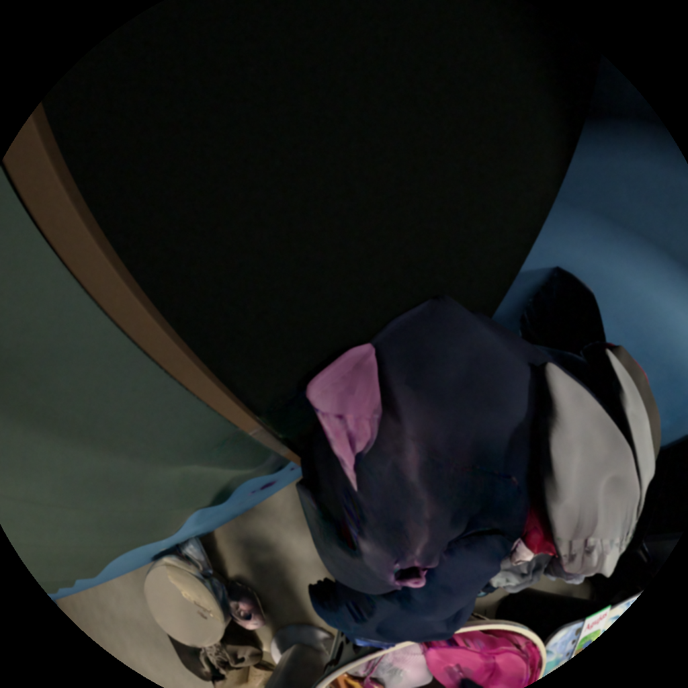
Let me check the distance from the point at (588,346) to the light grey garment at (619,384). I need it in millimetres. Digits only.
264
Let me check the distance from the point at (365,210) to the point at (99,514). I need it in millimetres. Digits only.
441
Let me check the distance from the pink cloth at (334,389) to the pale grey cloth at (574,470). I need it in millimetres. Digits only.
274
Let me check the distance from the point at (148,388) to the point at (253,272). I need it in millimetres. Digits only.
92
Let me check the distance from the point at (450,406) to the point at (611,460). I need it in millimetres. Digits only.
223
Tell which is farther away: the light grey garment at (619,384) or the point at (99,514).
light grey garment at (619,384)
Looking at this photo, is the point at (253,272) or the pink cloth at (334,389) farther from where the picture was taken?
pink cloth at (334,389)
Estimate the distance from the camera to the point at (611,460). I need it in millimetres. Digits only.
175
